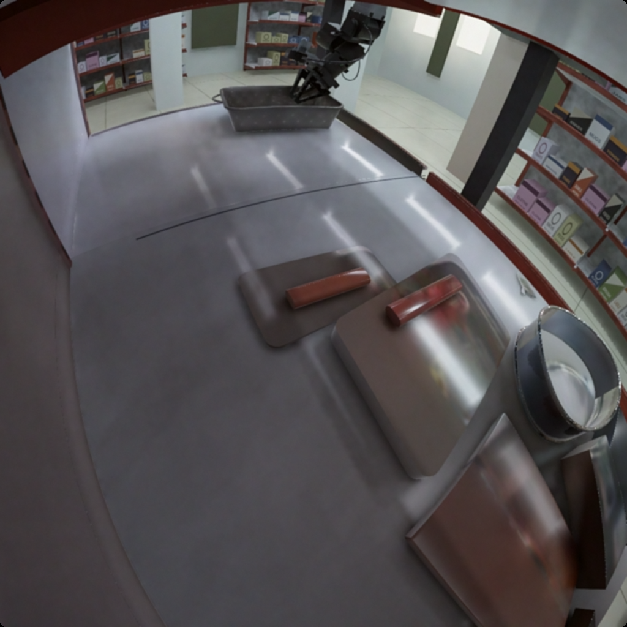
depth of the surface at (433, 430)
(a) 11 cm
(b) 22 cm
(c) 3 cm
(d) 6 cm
(b) 22 cm
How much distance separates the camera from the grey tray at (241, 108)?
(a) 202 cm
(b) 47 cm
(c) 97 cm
(b) 47 cm
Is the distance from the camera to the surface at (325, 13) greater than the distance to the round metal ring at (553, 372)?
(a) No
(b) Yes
(b) Yes
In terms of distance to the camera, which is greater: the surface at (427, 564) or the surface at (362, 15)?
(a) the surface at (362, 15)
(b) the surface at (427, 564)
(a) the surface at (362, 15)
